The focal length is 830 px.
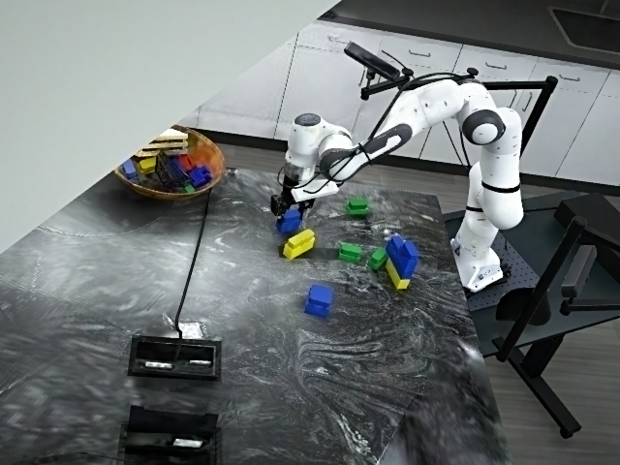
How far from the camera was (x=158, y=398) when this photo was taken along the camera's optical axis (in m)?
1.927

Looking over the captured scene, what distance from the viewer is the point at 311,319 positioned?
2.221 meters

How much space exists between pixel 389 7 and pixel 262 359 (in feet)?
8.125

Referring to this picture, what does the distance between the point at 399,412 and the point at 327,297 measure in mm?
360

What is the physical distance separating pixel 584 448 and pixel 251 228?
72.05 inches

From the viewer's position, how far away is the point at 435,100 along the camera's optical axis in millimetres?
2169

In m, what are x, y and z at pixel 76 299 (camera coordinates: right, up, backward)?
(-0.591, -0.170, -2.092)

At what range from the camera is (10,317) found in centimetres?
200.7

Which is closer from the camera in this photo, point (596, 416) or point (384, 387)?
point (384, 387)

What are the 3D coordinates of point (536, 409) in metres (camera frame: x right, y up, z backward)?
(0.949, -0.742, -3.474)

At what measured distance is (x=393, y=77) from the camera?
7.600ft

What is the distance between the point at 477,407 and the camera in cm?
212.1

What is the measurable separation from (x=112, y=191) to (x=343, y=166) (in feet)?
2.348

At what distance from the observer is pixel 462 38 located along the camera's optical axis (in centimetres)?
398.0

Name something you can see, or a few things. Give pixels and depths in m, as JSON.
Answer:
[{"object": "blue square block", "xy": [318, 305], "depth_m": 2.210}, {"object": "blue-purple block", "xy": [199, 175], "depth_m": 2.465}, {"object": "yellow block", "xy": [300, 243], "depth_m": 2.365}]

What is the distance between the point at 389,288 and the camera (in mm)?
2379

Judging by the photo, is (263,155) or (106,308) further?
(263,155)
